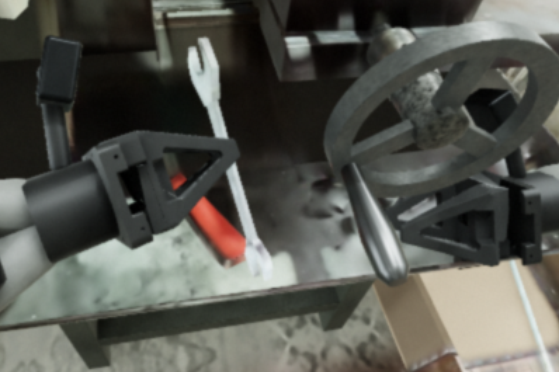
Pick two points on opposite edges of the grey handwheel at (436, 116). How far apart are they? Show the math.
Real size ≈ 12.8 cm
Edges: (353, 213), (517, 23)
Apparent size = √((517 - 353)² + (213 - 23)²) = 251 px
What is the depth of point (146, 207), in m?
0.292
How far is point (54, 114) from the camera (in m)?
0.298
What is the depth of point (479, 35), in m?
0.223
